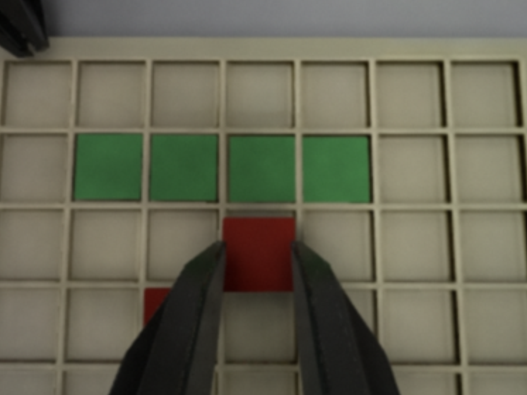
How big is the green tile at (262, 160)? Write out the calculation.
Physical size ≈ 2.4 cm
Edges: (262, 137), (262, 201)
Size in the image = 201 − 137 = 64 px
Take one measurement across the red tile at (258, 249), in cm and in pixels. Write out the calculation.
Physical size ≈ 2.5 cm
Edges: (258, 217), (258, 292)
Size in the image = 292 − 217 = 75 px
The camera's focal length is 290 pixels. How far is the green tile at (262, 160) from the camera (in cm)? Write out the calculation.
Distance = focal length × physical size ÷ size in the image = 290 × 2.4 ÷ 64 = 10.9 cm
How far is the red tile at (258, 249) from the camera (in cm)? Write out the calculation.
Distance = focal length × physical size ÷ size in the image = 290 × 2.5 ÷ 75 = 9.7 cm
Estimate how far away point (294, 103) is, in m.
0.112
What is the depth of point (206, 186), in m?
0.108
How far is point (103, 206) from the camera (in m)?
0.108
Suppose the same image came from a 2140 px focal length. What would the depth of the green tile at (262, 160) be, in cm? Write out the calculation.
Distance = focal length × physical size ÷ size in the image = 2140 × 2.4 ÷ 64 = 80.2 cm
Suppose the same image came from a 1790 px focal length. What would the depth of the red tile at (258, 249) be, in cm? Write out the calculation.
Distance = focal length × physical size ÷ size in the image = 1790 × 2.5 ÷ 75 = 59.7 cm
